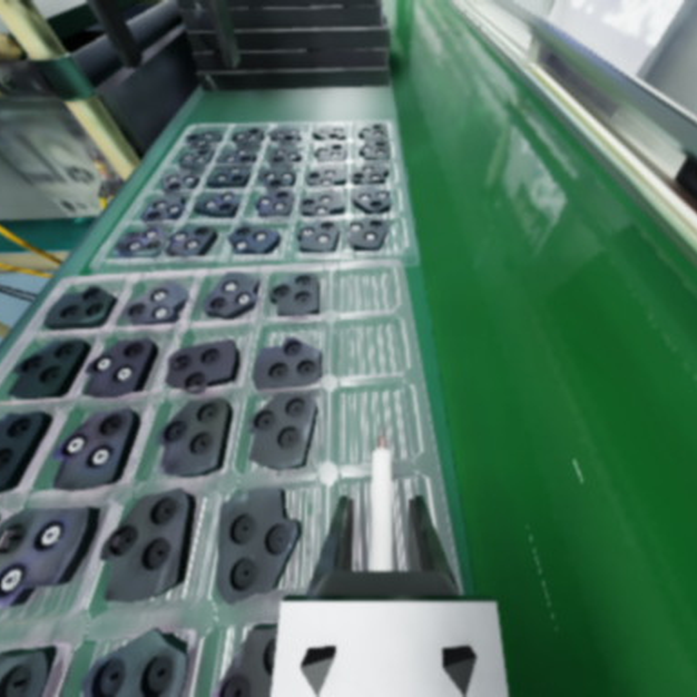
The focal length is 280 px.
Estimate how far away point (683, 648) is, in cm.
13.4
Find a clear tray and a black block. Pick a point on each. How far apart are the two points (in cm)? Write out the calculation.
Clear tray: pixel (398, 220), depth ≈ 29.4 cm
Black block: pixel (374, 206), depth ≈ 30.9 cm
Gap across the image ≈ 3.4 cm
Depth gap = 30.9 - 29.4 = 1.5 cm
Distance = sqrt(gap across the image^2 + depth gap^2) = sqrt(3.4^2 + 1.5^2) = 3.7 cm
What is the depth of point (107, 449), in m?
0.174
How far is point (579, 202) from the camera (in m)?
0.328
